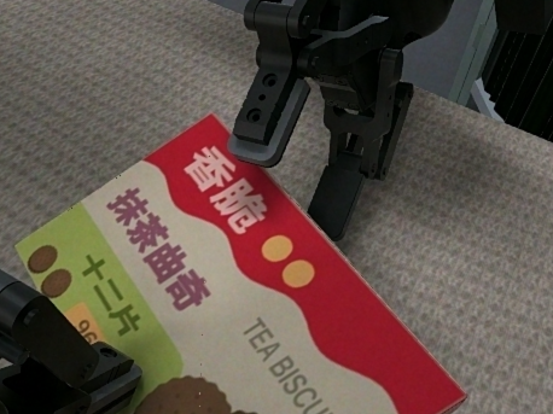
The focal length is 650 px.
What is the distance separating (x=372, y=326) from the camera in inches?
9.30

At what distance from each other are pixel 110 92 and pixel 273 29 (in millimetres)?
223

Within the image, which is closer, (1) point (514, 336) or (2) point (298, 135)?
(1) point (514, 336)

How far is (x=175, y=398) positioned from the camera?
249 millimetres

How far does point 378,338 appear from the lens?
0.234m

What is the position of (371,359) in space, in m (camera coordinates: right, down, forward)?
(0.034, 0.055, 0.232)

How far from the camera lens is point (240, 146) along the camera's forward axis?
0.256 meters

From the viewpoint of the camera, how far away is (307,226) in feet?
0.856

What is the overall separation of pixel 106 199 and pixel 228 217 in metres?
0.062

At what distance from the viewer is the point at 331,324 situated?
9.51 inches

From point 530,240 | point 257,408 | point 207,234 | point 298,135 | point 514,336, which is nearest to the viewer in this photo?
point 257,408

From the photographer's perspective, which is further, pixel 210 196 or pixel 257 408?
pixel 210 196

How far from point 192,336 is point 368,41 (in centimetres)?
14.7

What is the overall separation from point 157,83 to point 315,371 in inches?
10.78

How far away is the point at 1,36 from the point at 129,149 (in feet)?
0.474

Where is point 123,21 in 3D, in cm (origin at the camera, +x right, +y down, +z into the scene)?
(-11.4, -13.9, 49.0)

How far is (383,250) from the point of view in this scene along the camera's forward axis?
1.224 feet

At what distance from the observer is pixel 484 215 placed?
39.5cm

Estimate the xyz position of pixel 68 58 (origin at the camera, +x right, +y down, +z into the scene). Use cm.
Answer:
(-14.4, -10.3, 45.8)

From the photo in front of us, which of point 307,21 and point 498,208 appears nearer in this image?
point 307,21

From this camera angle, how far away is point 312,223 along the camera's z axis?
0.261 m

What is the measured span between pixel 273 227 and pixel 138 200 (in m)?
0.067

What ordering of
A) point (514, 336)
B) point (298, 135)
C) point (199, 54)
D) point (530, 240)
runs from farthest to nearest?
point (199, 54) → point (298, 135) → point (530, 240) → point (514, 336)
